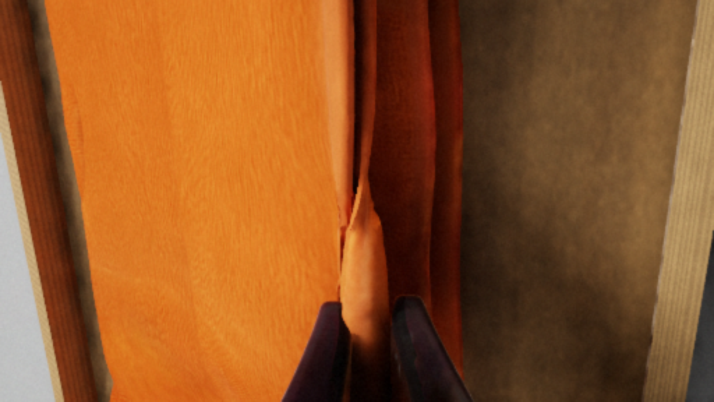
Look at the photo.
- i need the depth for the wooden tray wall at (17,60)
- Maybe 8.9 inches.
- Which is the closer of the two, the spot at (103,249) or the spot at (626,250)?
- Closer: the spot at (626,250)
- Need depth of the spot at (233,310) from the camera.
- Somewhere near 5.7 inches.
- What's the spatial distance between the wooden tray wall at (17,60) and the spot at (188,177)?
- 5.2 inches or so.
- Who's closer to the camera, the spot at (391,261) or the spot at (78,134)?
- the spot at (391,261)
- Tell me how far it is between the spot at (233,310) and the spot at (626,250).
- Best guess: 4.1 inches.
